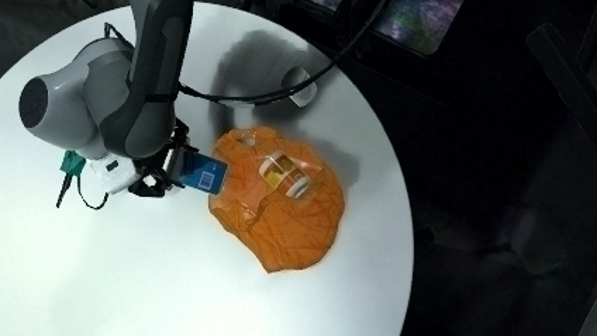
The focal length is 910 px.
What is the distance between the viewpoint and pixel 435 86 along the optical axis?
245.4cm

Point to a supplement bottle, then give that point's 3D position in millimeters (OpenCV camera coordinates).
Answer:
(280,168), at (-30, 0, 1518)

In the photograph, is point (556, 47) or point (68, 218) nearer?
point (556, 47)

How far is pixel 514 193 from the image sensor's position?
100.09 inches

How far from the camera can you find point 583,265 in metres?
2.491

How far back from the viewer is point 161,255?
1591 mm

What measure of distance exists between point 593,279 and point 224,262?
1301 mm

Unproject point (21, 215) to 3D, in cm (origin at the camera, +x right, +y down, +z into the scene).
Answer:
(-51.0, 8.8, 164.9)

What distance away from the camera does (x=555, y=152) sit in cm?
254.2

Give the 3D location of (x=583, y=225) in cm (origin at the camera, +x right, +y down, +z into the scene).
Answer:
(76.6, 15.7, 250.5)

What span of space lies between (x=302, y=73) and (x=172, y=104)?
0.348 metres

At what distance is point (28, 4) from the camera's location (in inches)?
111.42

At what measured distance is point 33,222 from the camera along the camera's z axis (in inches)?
64.70

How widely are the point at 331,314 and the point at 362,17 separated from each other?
0.546 m

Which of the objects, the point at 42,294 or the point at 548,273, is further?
the point at 548,273

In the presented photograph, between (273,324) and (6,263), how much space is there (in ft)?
1.688

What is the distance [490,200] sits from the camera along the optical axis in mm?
2549

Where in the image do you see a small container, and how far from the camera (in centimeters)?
(183, 166), 147.3 centimeters

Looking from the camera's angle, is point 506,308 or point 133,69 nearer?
point 133,69
